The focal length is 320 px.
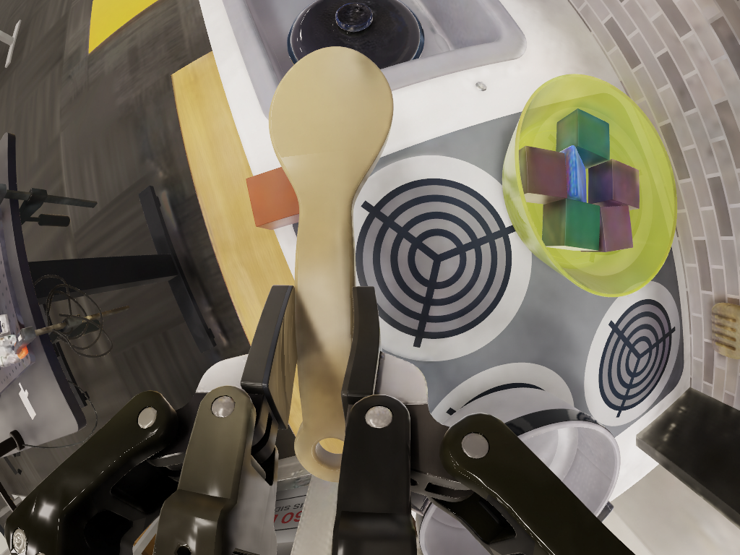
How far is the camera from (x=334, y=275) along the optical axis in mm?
93

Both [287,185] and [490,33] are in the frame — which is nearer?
[287,185]

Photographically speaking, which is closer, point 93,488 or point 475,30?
point 93,488

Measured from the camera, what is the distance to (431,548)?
136 mm

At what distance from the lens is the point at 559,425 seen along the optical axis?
0.119 metres

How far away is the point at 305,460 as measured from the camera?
0.322 ft

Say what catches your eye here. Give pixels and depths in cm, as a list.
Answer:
- green block (567, 214): 14.2 cm
- spoon (313, 127): 9.1 cm
- blue block (579, 193): 14.1 cm
- purple block (618, 235): 14.2 cm

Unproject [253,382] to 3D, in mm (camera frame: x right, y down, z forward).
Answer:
(-25, 23, 63)

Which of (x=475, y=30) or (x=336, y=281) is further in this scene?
(x=475, y=30)

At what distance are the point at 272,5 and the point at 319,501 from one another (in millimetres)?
1088

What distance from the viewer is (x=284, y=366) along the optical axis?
0.259 ft

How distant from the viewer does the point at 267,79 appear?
0.162 m

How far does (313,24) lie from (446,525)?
40.7 cm

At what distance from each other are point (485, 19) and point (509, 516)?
266mm

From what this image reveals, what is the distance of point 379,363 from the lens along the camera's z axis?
0.072 m

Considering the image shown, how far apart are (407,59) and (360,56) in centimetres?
17.0

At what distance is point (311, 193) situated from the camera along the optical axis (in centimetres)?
9.1

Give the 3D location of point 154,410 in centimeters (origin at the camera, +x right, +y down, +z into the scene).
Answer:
(-4.5, 2.8, 5.2)
